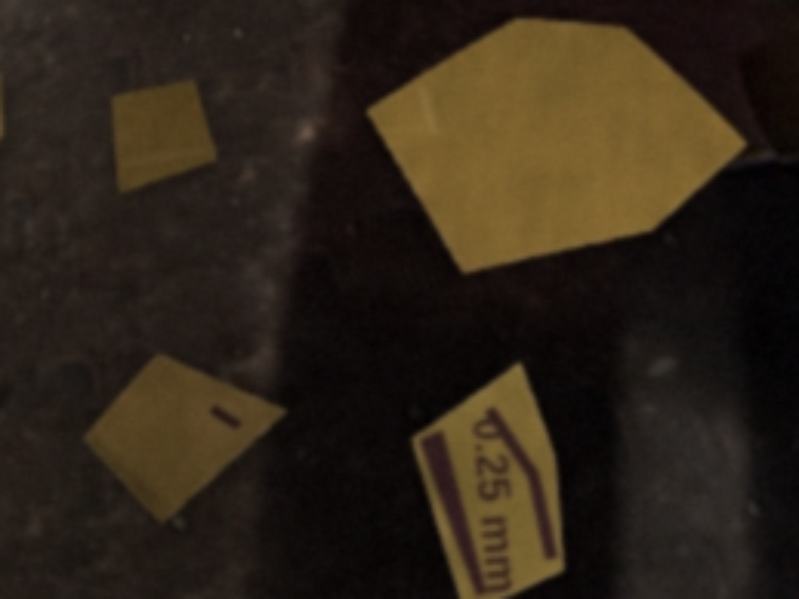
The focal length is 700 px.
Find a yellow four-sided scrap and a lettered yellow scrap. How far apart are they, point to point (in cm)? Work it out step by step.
Yellow four-sided scrap: pixel (183, 421), depth ≈ 12.7 cm
Lettered yellow scrap: pixel (492, 467), depth ≈ 12.6 cm
Gap across the image ≈ 6.0 cm
Depth gap = 12.7 - 12.6 = 0.1 cm
Straight-line distance = sqrt(gap across the image^2 + depth gap^2) = sqrt(6.0^2 + 0.1^2) = 6.0 cm
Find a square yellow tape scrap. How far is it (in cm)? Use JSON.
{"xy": [177, 140], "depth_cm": 14.9}
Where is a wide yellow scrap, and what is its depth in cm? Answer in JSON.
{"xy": [535, 91], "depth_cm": 15.4}
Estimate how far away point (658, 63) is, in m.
0.158
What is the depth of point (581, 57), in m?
0.158
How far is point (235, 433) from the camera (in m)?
0.127
